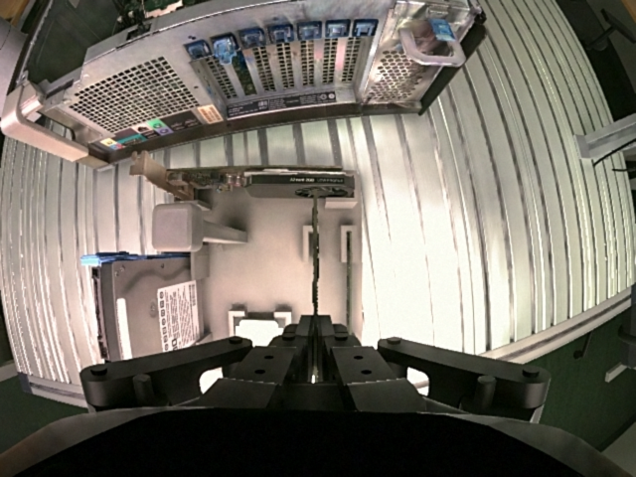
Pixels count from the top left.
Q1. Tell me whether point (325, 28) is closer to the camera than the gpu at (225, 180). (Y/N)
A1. Y

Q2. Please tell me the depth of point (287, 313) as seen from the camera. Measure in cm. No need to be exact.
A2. About 28 cm from the camera.

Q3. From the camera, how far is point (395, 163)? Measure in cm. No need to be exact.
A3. Maybe 31 cm.

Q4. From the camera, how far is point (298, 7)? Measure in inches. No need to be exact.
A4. 6 in.

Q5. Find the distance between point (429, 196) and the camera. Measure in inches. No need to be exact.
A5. Roughly 12 in from the viewpoint.

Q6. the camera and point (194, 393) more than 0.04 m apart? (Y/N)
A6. Y

